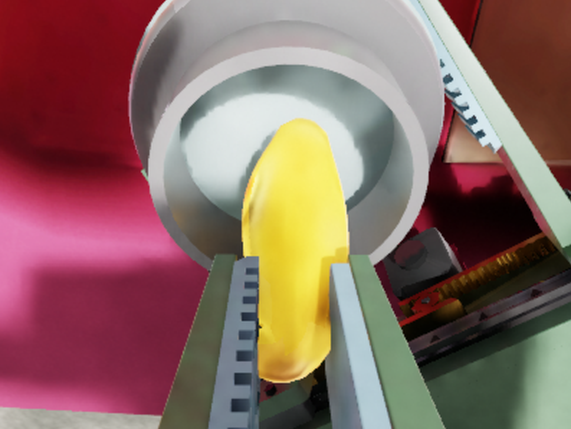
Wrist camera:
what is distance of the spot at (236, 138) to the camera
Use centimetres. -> 13 cm
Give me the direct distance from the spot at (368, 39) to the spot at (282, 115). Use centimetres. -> 3 cm
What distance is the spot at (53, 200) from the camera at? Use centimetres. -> 21 cm
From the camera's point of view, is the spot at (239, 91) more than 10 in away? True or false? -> false
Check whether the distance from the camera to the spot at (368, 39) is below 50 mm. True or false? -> false
